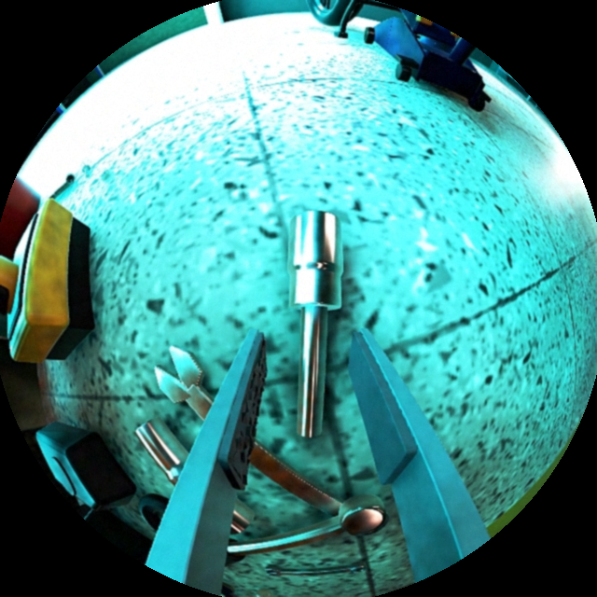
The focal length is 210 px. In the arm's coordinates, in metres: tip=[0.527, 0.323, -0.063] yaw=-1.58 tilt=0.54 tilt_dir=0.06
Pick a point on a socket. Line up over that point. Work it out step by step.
Socket: pixel (308, 229)
Going straight down, the gripper lands at: (309, 351)
Gap right in the image: about 0.000 m
Gap up in the image: about 0.051 m
Image right, in the arm's axes = (cos(yaw), sin(yaw)) = (cos(-1.58), sin(-1.58)) = (-0.009, -1.000)
Image up, in the arm's axes = (-sin(yaw), cos(yaw)) = (1.000, -0.009)
Move = gap right * image right + gap up * image up = 0.000 * (-0.009, -1.000) + 0.051 * (1.000, -0.009) = (0.051, 0.000) m
New position = tip + move = (0.527, 0.323) + (0.051, 0.000) = (0.578, 0.323) m
Distance to move = sqrt(0.051^2 + 0.000^2) = 0.051 m
Lined up before the move (within 0.02 m)? 0.051 >= 0.02, so no
